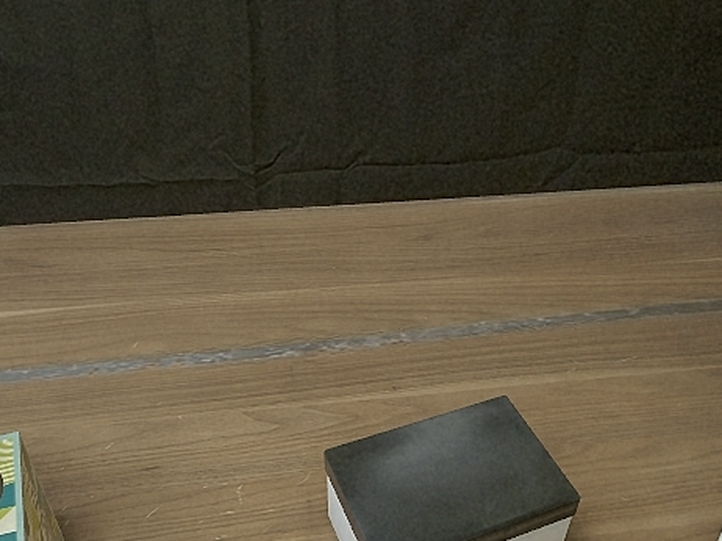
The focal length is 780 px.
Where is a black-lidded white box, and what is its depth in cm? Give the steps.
Location: (516, 485)
Endpoints: (348, 520), (545, 447)
Apparent size = √((545 − 348)² + (520 − 447)²) = 210 px
Real size ≈ 16.5 cm
Distance = focal length × real size ÷ apparent size = 780 × 16.5 ÷ 210 = 61.3 cm
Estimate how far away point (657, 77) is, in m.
0.97
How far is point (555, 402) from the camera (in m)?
0.76
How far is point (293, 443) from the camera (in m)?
0.71
